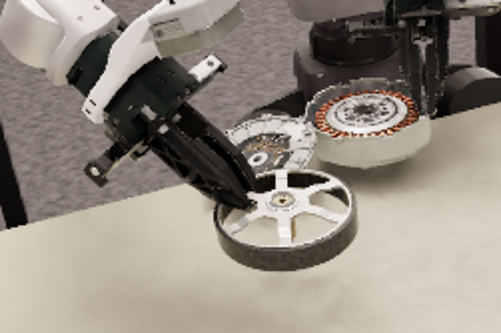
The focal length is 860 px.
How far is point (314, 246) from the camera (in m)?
0.480
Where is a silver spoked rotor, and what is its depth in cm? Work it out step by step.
Position in the image: (272, 202)
Opposite edges: (214, 219), (358, 219)
Size in pixels = 358 - 214 = 144 px
Actual size ≈ 8.5 cm
Distance from the camera = focal length · actual size / size in pixels = 860 · 8.5 / 144 = 50.8 cm
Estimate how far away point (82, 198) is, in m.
2.236
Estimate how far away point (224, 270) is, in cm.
57.9
